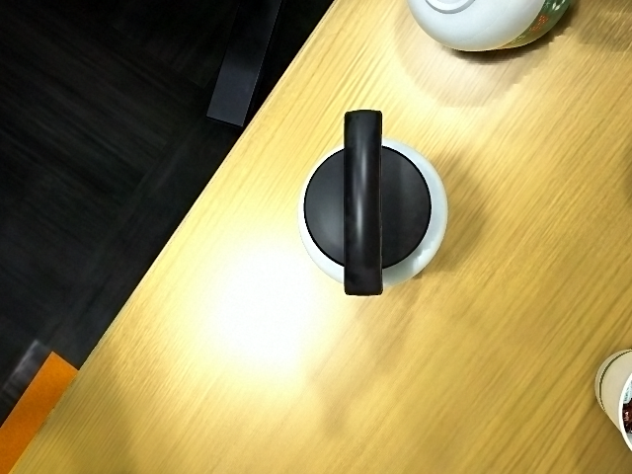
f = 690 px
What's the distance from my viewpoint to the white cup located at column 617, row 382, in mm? 500
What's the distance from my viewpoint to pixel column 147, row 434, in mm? 617
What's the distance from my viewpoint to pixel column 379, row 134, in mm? 328
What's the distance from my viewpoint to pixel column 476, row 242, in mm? 593
